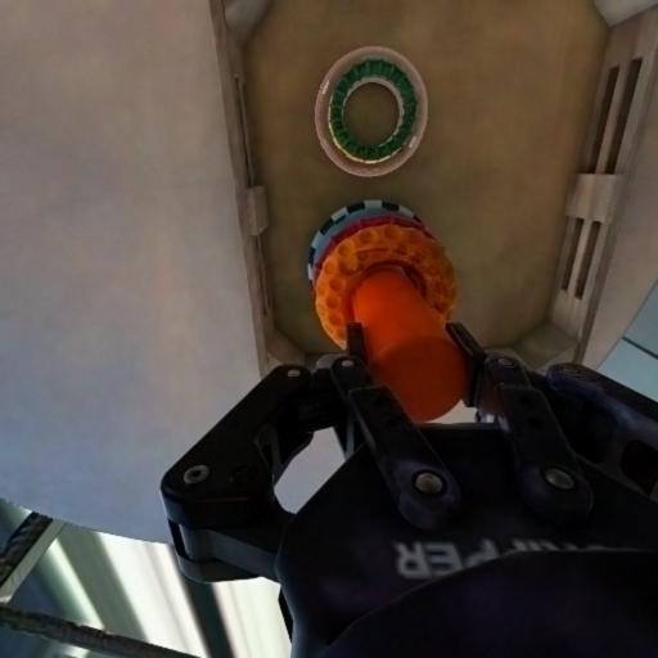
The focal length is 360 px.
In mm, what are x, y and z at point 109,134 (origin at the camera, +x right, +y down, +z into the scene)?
(-176, -157, 292)

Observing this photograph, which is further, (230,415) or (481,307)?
(481,307)

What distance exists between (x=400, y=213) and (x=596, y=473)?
209mm

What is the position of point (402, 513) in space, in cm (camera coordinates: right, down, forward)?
(1.4, 3.6, 7.1)

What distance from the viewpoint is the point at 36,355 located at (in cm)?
37.5

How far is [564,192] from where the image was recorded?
0.30 metres

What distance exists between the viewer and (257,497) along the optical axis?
0.248ft

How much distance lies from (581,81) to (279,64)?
22.6 cm

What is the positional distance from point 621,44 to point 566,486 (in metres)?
0.33

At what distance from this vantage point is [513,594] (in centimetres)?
3.6

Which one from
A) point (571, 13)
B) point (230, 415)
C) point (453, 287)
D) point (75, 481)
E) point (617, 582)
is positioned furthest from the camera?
point (75, 481)

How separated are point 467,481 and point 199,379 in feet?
1.15

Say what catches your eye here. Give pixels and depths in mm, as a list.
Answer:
- clear ring (396,161): 276 mm
- orange ring (334,301): 222 mm
- green ring (408,125): 259 mm

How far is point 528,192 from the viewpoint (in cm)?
30.4

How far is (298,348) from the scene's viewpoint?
0.36m

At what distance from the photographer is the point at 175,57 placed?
27.1cm

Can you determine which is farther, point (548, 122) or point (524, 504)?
point (548, 122)

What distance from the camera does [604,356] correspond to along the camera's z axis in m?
0.37
